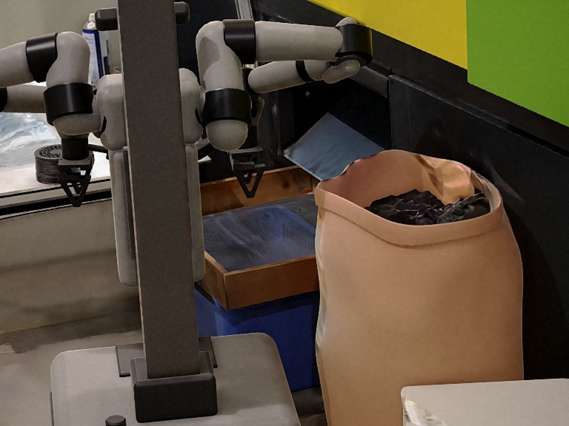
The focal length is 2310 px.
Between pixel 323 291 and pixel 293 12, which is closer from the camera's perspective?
pixel 323 291

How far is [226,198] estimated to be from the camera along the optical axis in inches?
209.44

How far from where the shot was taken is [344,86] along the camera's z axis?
211.03 inches

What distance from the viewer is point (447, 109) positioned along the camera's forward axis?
4593 mm

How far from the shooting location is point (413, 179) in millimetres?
4630

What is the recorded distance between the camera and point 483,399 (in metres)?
4.28

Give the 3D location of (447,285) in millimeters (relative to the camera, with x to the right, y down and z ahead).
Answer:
(304, 136, 4286)

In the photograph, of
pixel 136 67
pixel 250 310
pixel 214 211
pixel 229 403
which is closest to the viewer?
pixel 136 67

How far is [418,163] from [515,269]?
367 mm

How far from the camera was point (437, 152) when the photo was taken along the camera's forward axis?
466.7cm

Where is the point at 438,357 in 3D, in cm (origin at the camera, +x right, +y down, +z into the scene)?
(29.1, 27.3, 434.1)

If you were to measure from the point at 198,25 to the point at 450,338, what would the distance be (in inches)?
59.26

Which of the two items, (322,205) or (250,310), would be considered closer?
(322,205)

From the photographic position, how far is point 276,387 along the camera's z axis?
15.000ft

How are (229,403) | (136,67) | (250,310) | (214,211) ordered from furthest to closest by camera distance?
(214,211) > (250,310) > (229,403) > (136,67)

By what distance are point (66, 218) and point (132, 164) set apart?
5.911 ft

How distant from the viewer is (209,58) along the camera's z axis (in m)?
4.42

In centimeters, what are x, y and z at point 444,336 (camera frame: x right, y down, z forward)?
(30.0, 23.3, 432.8)

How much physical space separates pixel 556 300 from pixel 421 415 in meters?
0.38

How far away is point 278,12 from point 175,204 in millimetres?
993

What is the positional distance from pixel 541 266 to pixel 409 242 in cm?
30.4

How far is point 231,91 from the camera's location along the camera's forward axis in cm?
439.5

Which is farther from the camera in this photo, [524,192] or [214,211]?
[214,211]
